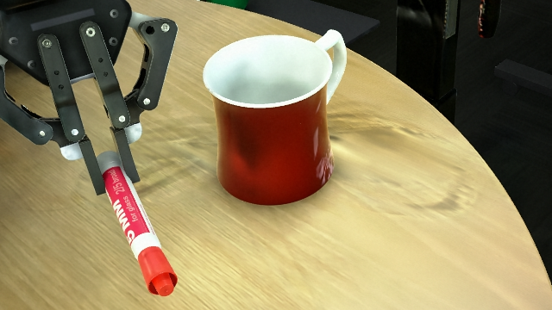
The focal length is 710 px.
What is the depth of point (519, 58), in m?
2.001
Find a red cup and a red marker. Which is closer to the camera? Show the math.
Red cup: pixel (288, 74), depth ≈ 54.6 cm
Red marker: pixel (135, 214), depth ≈ 42.7 cm
Depths: 42.7 < 54.6
Answer: red marker
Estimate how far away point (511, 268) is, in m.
0.464
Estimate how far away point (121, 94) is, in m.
0.442
